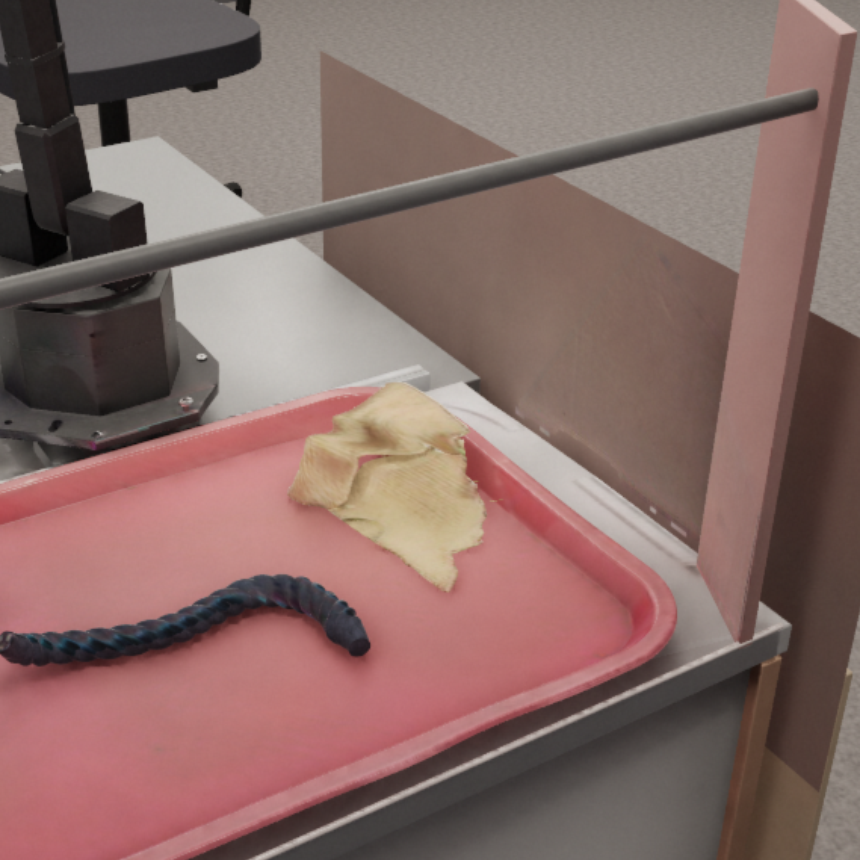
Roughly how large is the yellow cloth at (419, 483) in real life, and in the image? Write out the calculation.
Real span: about 9.7 cm
Edges: (332, 430), (483, 522)
Apparent span = sqrt((483 - 332)^2 + (522 - 430)^2) = 177 px
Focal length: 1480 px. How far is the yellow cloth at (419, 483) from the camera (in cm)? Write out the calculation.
Distance = focal length * real span / apparent span = 1480 * 9.7 / 177 = 81.1 cm
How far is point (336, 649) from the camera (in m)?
0.717
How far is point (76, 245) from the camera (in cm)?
84.1
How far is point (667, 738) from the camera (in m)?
0.742
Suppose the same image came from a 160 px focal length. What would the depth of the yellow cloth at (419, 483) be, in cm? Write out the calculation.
Distance = focal length * real span / apparent span = 160 * 9.7 / 177 = 8.8 cm
